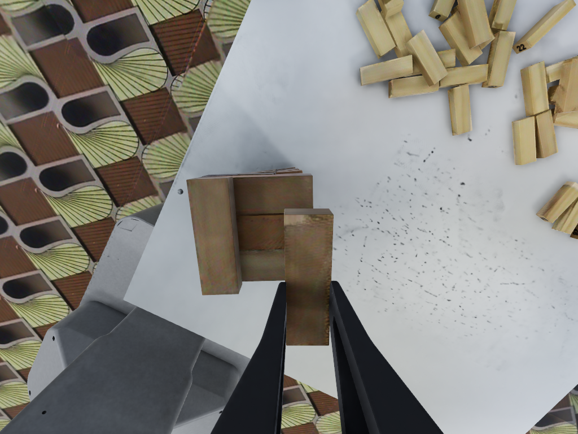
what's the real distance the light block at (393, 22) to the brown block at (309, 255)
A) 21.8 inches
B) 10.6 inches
B) 10.6 inches
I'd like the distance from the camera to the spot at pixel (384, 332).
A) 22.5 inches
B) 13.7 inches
B) 13.7 inches
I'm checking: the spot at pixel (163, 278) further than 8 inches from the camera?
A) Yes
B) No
A) Yes
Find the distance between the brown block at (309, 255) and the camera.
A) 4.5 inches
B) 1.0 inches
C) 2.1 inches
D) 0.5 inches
A) 4.5 inches
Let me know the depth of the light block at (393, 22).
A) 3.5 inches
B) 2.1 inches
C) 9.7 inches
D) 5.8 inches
C) 9.7 inches
